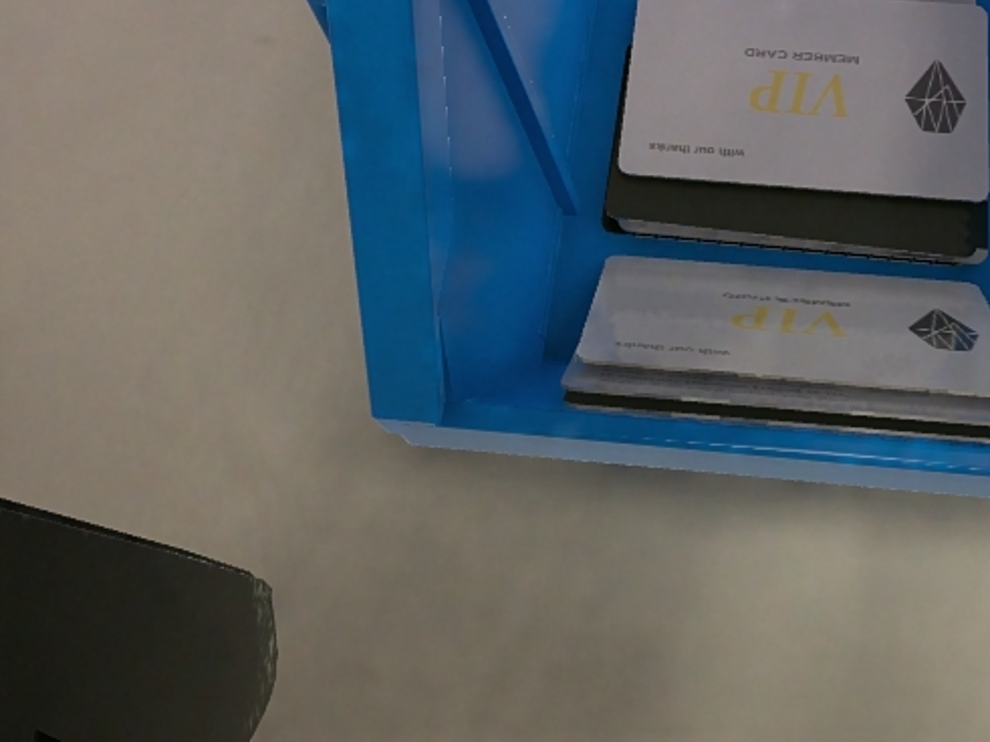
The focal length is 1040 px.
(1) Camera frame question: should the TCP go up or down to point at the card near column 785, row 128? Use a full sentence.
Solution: Going by the hand-eye camera, the hand must shift toward the card near column 785, row 128 up.
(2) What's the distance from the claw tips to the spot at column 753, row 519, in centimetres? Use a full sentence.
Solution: The separation between the fingertips and the spot at column 753, row 519 measures 12.0 centimeters.
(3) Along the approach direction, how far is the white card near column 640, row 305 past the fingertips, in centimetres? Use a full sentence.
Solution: To be level with the white card near column 640, row 305, the gripper must still advance 11.2 centimeters.
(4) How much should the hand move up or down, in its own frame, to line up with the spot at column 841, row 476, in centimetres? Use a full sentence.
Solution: For the arm to point straight at the spot at column 841, row 476, its up/down shift in the end effector's frame is 3.2 centimeters down.
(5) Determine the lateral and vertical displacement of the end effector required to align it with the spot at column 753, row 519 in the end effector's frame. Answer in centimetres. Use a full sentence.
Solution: The sideways and vertical offset from the gripper's axis to the spot at column 753, row 519 is 2.3 centimeters right and 6.2 centimeters down.
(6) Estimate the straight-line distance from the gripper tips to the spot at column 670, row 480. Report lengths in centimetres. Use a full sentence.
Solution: The separation between the fingertips and the spot at column 670, row 480 measures 12.1 centimeters.
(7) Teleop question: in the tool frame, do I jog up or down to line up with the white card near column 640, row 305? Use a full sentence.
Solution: To aim directly at the white card near column 640, row 305, the end effector must shift, in its own frame, down.
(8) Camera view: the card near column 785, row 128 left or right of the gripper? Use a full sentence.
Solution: In the photo, the card near column 785, row 128 is found to the right of the gripper.
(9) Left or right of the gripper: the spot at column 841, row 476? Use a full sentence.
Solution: The spot at column 841, row 476 lies to the gripper's right.
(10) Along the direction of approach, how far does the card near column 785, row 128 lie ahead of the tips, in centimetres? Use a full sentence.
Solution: Ignoring sideways offset, the card near column 785, row 128 is ahead of the fingertips along the approach axis by 15.2 centimeters.
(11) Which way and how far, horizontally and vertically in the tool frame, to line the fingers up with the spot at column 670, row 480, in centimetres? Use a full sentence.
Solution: In the tool frame, pointing the fingers straight at the spot at column 670, row 480 calls for a shift of 0.5 centimeters right and 5.6 centimeters down.
